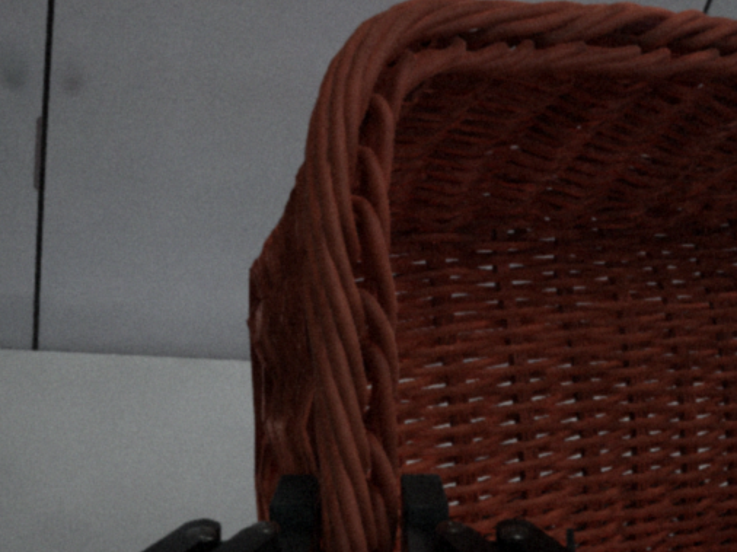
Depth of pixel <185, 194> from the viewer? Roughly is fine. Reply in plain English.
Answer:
Pixel <185, 194> sits 24 in from the camera.
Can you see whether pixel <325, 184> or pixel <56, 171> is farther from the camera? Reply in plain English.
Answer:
Seen from the camera, of pixel <325, 184> and pixel <56, 171> the further one is pixel <56, 171>.
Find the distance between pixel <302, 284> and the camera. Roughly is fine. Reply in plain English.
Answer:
The distance from the camera to pixel <302, 284> is 7 in.
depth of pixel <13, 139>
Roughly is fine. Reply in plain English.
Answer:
In this image, the depth of pixel <13, 139> is roughly 22 in.
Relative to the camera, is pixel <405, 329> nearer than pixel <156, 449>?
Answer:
yes
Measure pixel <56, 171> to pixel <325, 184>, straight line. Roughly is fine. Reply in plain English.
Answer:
The straight-line distance between pixel <56, 171> and pixel <325, 184> is 18 in.
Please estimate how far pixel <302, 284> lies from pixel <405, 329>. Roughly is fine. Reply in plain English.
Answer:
Straight-line distance, pixel <302, 284> to pixel <405, 329>: 4 in.
